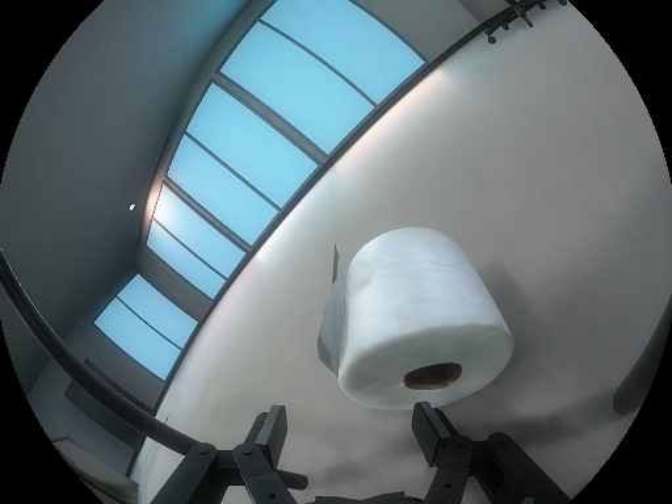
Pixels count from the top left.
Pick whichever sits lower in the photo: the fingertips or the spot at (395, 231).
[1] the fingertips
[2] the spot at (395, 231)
1

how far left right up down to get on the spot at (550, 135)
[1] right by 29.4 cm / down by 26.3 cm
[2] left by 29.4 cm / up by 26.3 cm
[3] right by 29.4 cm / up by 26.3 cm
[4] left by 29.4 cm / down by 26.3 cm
3

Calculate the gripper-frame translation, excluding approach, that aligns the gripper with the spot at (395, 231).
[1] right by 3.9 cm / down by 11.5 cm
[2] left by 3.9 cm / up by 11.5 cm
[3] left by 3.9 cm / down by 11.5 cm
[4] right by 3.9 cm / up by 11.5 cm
4

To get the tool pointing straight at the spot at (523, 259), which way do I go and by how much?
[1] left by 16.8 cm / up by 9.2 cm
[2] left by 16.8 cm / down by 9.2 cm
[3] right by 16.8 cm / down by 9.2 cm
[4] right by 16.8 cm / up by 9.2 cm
4

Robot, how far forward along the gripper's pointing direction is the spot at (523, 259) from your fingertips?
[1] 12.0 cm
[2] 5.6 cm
2

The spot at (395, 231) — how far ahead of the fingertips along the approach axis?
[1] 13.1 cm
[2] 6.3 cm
2

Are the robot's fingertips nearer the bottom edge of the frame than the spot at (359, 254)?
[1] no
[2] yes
2

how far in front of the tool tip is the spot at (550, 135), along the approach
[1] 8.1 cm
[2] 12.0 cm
1

